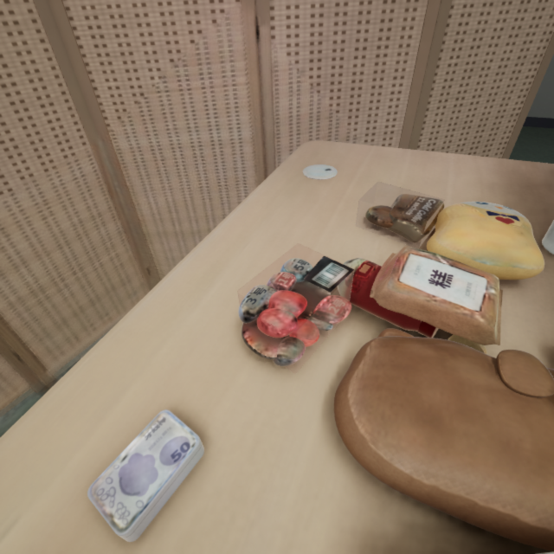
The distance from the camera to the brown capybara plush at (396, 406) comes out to 23.8 cm.
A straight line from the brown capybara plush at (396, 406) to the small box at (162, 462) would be 18.7 cm long.
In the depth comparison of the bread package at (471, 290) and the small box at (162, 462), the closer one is the small box.
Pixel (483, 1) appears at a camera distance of 87.6 cm.
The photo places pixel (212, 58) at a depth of 86.2 cm.
